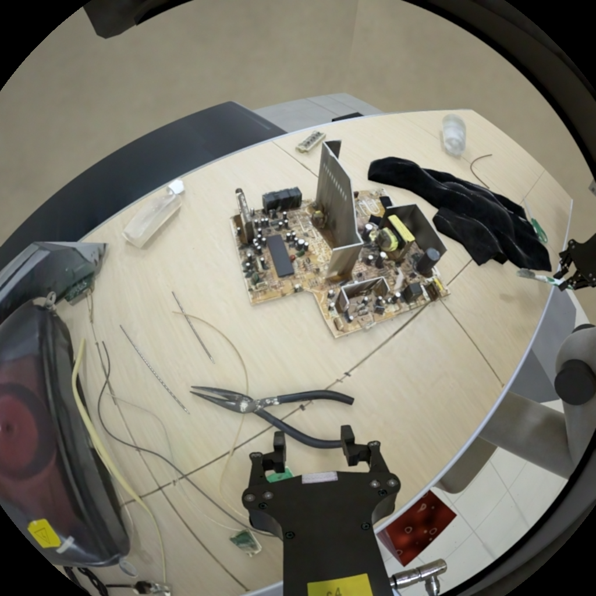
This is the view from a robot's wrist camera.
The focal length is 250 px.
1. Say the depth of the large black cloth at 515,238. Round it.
Around 34 cm.
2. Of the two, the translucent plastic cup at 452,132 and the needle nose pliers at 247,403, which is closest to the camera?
The needle nose pliers is closer.
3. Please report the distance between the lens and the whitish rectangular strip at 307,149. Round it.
I'd say 41 cm.
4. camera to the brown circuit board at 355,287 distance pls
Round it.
Its depth is about 28 cm.
